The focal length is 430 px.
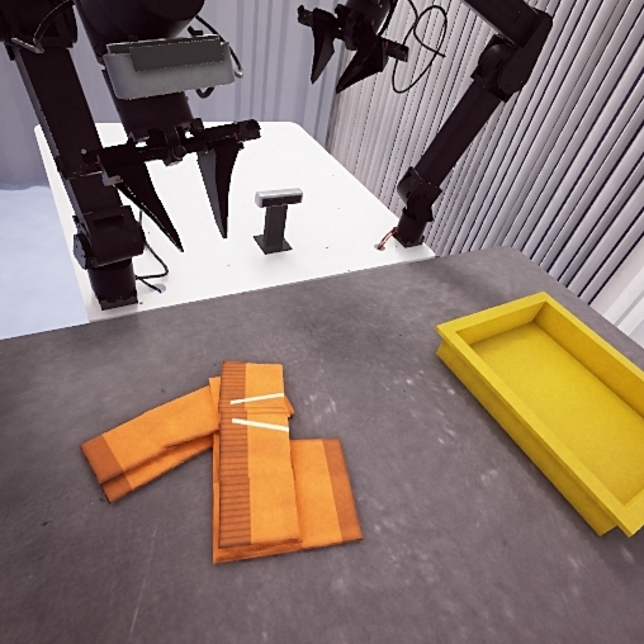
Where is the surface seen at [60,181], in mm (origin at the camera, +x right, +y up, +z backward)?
(-519, 280, -886)

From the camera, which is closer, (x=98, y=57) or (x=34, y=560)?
(x=98, y=57)

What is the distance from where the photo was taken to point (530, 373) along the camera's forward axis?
2.337ft

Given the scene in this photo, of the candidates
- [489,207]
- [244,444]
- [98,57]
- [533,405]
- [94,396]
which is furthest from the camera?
[489,207]

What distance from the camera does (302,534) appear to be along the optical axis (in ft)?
1.55

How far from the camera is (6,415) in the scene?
1.723 feet

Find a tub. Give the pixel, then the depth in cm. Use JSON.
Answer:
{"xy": [595, 420], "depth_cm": 65.9}

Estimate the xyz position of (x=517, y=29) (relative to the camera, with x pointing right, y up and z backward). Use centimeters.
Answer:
(31.5, 46.9, -66.9)

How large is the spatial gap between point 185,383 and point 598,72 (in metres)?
1.71

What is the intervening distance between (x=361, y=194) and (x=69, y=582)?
3.070 ft

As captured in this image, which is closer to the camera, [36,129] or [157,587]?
[157,587]

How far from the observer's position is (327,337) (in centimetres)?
70.2

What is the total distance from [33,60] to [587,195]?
171.3cm

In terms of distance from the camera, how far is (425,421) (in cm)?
61.2

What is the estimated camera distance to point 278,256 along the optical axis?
0.84 meters

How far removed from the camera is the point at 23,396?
1.791ft

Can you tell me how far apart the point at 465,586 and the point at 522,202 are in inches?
68.80

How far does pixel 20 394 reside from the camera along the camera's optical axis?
0.55 meters

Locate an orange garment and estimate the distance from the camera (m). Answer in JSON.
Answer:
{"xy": [252, 462], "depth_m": 0.508}
